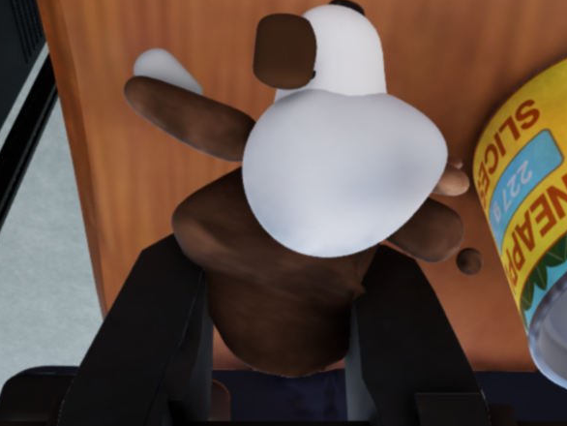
Now determine: the spot at pixel (x=375, y=383) or the spot at pixel (x=325, y=181), which is farther from the camera?
the spot at pixel (x=375, y=383)

Which is nearer to the camera, would you say: the spot at pixel (x=489, y=96) or the spot at pixel (x=193, y=417)?
the spot at pixel (x=193, y=417)

Is it the spot at pixel (x=65, y=105) or the spot at pixel (x=339, y=282) that's farther from the camera?
the spot at pixel (x=65, y=105)

What's the camera depth reading for the spot at pixel (x=211, y=87)?
0.156 metres

